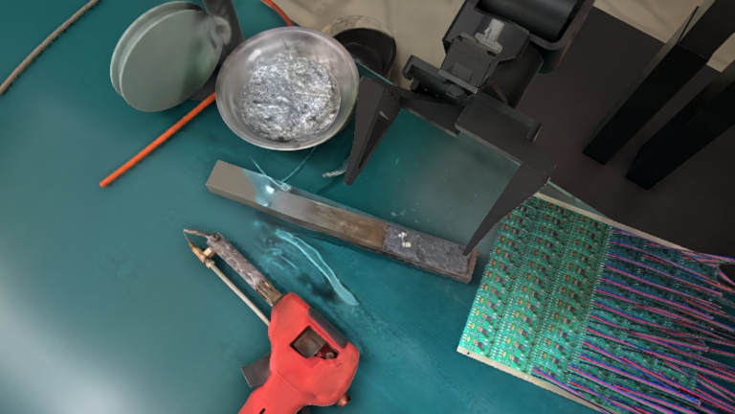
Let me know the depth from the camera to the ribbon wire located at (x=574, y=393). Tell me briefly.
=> Close to 465 mm.
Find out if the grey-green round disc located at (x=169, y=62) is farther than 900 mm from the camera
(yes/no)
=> No
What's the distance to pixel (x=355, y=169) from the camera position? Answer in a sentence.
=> It's about 419 mm away.
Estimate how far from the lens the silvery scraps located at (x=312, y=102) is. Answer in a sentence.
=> The depth is 548 mm.
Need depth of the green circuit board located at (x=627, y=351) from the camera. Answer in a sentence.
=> The depth is 482 mm.
